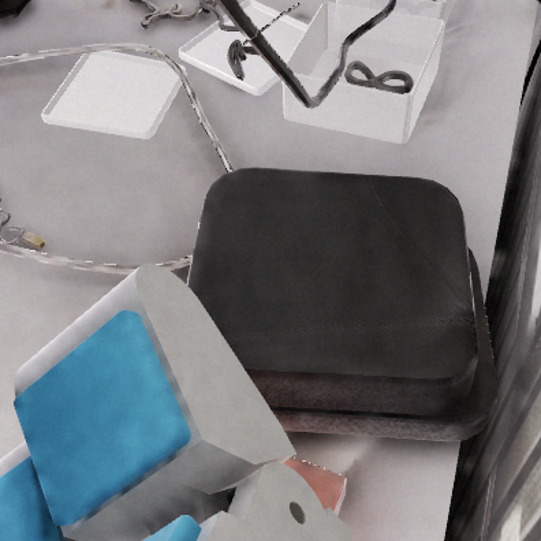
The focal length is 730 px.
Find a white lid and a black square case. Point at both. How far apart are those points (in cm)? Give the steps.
White lid: at (105, 96), depth ≈ 35.5 cm
Black square case: at (343, 286), depth ≈ 24.7 cm
Gap in the image plane ≈ 14.6 cm
Depth gap = 35.5 - 24.7 = 10.8 cm
Total distance = √(gap in the image plane² + depth gap²) = √(14.6² + 10.8²) = 18.2 cm
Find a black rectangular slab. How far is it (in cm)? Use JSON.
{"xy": [3, 12], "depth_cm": 38.7}
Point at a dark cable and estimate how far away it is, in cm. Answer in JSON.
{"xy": [286, 73], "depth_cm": 18.1}
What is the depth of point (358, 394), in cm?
23.7
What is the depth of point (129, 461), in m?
0.09
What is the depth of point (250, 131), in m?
0.34
